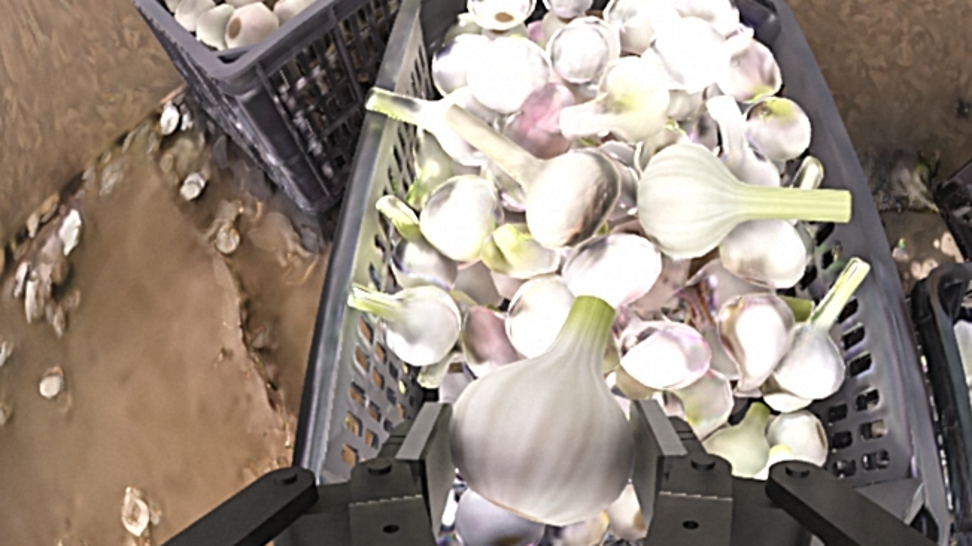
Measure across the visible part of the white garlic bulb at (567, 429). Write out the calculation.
True span ≈ 4.1 cm
Edge pixels: (512, 363), (621, 494)
Span in pixels = √((621 - 512)² + (494 - 363)²) = 170 px
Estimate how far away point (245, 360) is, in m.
0.516
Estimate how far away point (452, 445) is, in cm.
14.0
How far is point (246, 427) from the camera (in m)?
0.516
